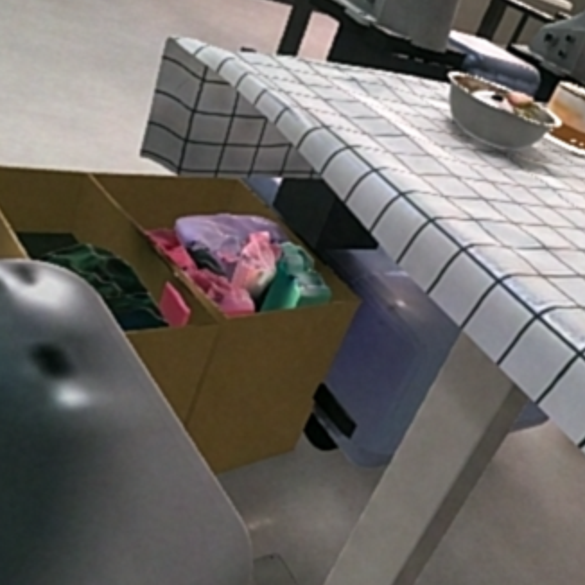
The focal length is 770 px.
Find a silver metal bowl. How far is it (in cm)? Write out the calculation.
Pixel: (483, 112)
Opposite edges: (448, 92), (541, 138)
Size in the image = √((541 − 448)² + (138 − 92)²) = 104 px
Real size ≈ 11.0 cm
Distance = focal length × real size / size in the image = 770 × 11.0 / 104 = 81.4 cm
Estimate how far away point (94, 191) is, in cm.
123.4
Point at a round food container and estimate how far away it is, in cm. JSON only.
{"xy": [576, 121], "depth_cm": 94.6}
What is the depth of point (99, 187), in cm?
122.1
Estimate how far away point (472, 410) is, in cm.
76.6
